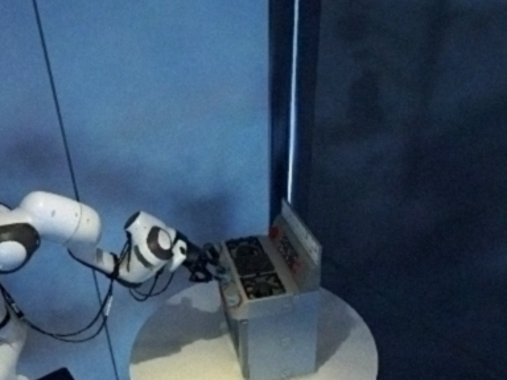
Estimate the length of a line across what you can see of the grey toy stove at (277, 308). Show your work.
True span: about 51.0 cm
Edge pixels: (264, 235), (290, 379)
Span in pixels = sqrt((290 - 264)^2 + (379 - 235)^2) = 146 px
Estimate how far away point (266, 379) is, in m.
1.559
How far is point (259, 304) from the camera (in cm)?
139.3
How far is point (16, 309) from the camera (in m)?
1.181
